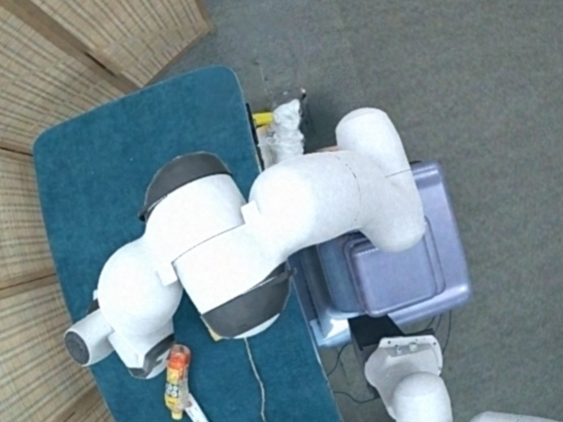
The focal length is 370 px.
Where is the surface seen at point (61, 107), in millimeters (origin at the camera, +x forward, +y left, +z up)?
(1336, 934, 407)

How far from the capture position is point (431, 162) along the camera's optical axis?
1.299 meters

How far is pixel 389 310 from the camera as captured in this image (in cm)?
92.0

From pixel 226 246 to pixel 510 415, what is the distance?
0.549m

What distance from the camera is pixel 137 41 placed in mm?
1378

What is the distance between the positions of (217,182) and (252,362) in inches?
28.18

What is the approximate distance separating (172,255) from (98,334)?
14.71 inches

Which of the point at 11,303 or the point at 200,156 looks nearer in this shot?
the point at 200,156

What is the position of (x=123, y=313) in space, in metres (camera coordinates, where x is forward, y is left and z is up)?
(0.390, 0.184, -0.112)

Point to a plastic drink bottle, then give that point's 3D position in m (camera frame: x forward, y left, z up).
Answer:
(178, 391), at (0.923, 0.304, -0.482)

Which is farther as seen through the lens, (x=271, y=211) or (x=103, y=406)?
(x=103, y=406)

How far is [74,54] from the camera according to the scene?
3.776 ft

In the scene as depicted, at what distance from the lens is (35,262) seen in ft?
4.192

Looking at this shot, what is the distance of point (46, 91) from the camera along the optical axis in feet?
3.896

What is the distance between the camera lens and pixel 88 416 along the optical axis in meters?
1.197

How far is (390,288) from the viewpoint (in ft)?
3.011

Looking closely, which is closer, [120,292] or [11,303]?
[120,292]

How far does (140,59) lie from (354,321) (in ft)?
4.568
